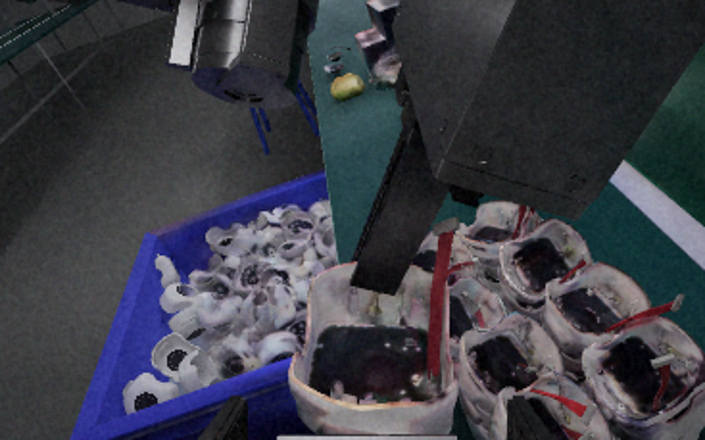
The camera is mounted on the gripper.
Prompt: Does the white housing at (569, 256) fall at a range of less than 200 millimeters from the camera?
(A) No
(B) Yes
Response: (A)

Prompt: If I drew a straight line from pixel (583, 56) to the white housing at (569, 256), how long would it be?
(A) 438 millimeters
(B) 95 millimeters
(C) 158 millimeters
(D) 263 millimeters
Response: (A)

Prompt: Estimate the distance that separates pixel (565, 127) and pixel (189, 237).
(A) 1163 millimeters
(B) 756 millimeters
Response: (A)

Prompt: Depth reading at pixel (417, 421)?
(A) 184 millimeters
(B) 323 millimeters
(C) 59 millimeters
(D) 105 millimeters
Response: (A)

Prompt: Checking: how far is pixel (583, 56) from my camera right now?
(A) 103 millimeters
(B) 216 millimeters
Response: (A)

